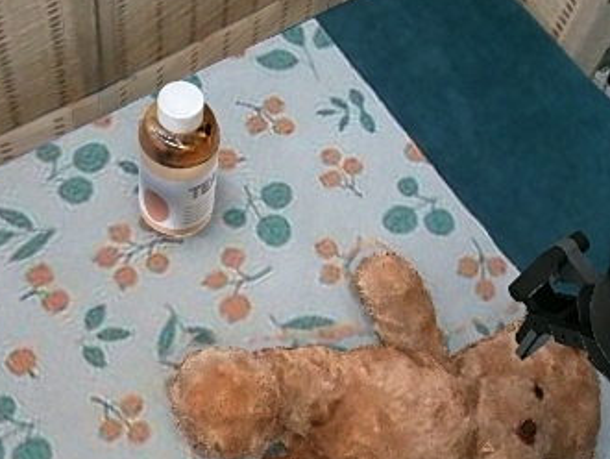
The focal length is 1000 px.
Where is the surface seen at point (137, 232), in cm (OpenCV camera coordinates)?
(-15.7, 0.3, 94.0)

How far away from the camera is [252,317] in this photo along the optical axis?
91.2cm

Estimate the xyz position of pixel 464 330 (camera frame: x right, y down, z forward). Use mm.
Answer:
(150, 94, 933)

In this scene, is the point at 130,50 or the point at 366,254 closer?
the point at 366,254

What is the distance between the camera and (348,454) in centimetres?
79.9

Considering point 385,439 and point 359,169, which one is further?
point 359,169

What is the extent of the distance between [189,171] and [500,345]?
295 mm

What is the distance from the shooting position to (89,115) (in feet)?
4.003

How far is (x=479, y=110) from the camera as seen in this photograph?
1064 mm

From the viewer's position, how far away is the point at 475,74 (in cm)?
108.7

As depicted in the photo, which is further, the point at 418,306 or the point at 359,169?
the point at 359,169

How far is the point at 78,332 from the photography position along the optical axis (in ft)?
2.902

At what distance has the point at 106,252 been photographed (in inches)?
36.44

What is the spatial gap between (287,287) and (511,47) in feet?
1.314

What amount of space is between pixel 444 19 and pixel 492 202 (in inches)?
9.43

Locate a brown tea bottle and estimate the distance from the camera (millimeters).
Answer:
(187,197), 874 millimeters

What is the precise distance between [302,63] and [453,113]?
0.556 feet

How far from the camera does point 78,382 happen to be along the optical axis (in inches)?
33.96

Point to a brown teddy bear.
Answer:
[341, 415]
